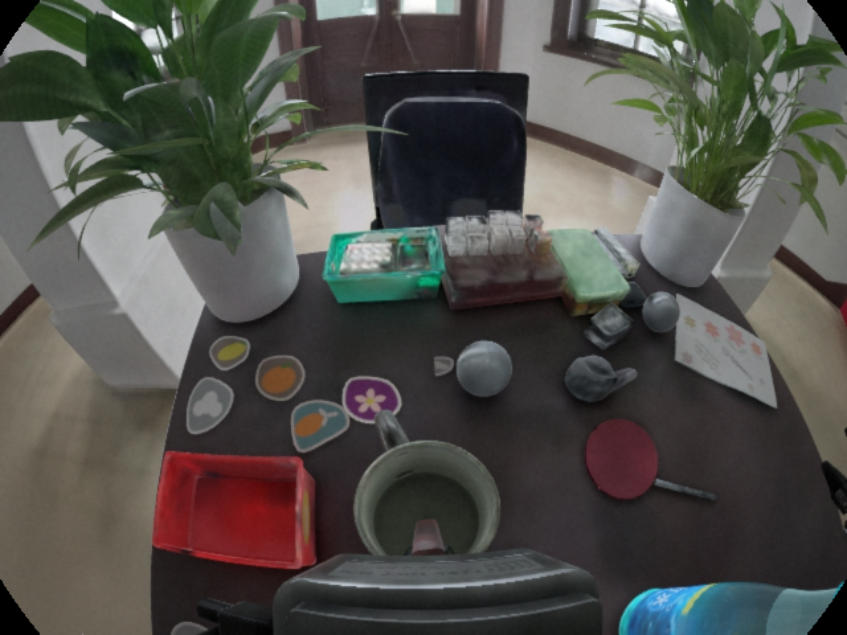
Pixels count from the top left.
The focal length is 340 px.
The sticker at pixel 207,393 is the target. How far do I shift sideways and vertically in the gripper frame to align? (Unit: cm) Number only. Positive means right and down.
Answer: [-25.8, -5.3]
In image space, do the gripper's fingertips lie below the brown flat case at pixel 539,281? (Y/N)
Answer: Y
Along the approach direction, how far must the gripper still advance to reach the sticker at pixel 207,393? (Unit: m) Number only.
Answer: 0.182
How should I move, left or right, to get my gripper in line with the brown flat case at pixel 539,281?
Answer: right
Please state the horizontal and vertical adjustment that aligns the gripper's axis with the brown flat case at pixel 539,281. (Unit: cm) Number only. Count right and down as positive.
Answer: [14.3, -19.5]
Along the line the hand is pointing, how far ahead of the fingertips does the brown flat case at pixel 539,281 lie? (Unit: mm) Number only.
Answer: 241
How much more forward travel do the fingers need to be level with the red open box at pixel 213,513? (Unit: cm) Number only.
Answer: 10.2
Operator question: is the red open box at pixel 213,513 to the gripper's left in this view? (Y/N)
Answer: Y
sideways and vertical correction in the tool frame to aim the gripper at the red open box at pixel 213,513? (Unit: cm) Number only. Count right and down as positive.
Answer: [-20.7, 5.7]
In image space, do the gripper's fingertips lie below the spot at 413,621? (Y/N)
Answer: N
